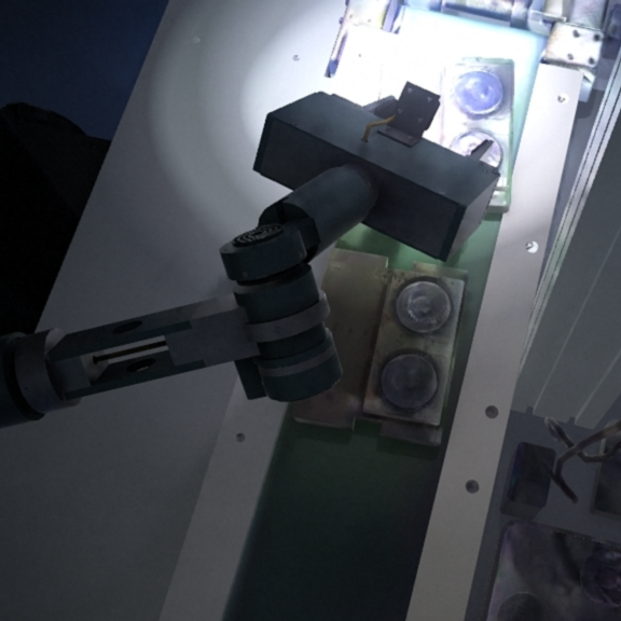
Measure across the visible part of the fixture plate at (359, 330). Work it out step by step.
Actual size ≈ 13.2 cm
Opposite edges: (367, 421), (395, 268)
Size in pixels = √((395 - 367)² + (421 - 268)²) = 156 px
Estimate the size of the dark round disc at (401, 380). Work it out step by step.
Actual size ≈ 4.4 cm
Opposite edges: (381, 380), (436, 380)
Size in pixels = 436 - 381 = 55 px
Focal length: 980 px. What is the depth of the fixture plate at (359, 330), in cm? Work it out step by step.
Distance from the camera = focal length · actual size / size in pixels = 980 · 13.2 / 156 = 82.9 cm
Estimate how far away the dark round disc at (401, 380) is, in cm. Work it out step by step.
Distance from the camera = focal length · actual size / size in pixels = 980 · 4.4 / 55 = 78.4 cm
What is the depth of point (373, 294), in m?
0.833
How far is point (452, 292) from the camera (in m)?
0.823
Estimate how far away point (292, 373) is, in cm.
54.6
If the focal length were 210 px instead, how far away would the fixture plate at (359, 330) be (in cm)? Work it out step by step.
Distance from the camera = focal length · actual size / size in pixels = 210 · 13.2 / 156 = 17.8 cm
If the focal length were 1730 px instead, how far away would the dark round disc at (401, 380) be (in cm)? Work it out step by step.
Distance from the camera = focal length · actual size / size in pixels = 1730 · 4.4 / 55 = 138.4 cm
